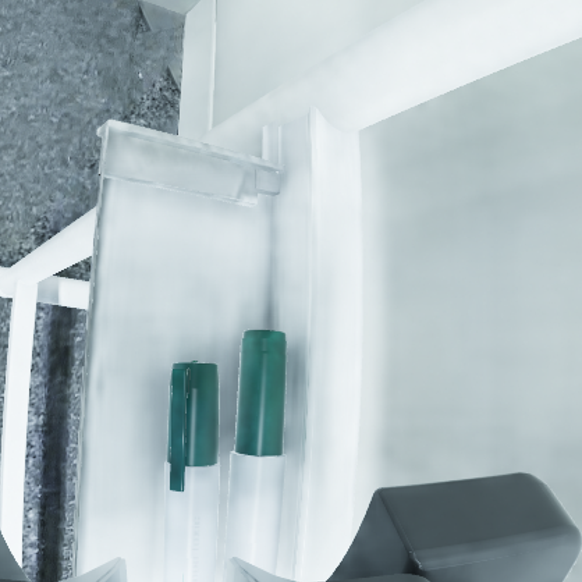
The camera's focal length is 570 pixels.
What's the z-distance of the marker at <188, 528> from the camera (cm)?
=> Roughly 16.5 cm
What's the z-distance of the point at <6, 164> from the camera (cm)?
=> Roughly 77.1 cm
What's the z-distance of the point at <479, 252> from the camera (cm)?
=> Roughly 49.1 cm
What's the z-distance of the point at <371, 419> from the camera (cm)?
=> Roughly 56.1 cm
